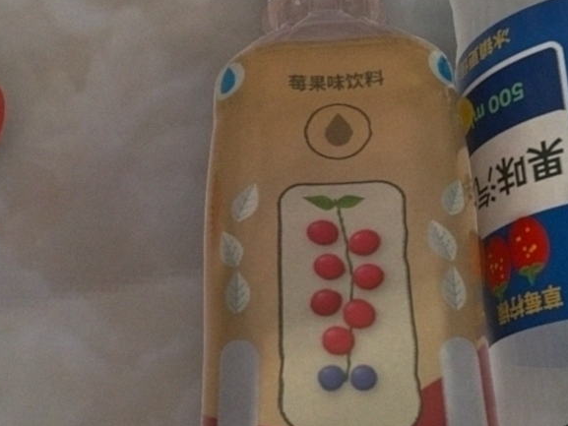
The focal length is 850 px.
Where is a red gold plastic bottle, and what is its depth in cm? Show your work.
Position in the image: (311, 200)
Opposite edges: (203, 305), (483, 305)
Size in pixels = 483 - 203 = 280 px
Real size ≈ 5.8 cm
Depth = focal length * real size / size in pixels = 850 * 5.8 / 280 = 17.6 cm
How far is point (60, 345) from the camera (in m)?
0.245
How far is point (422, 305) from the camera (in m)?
0.172
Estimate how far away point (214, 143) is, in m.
0.204
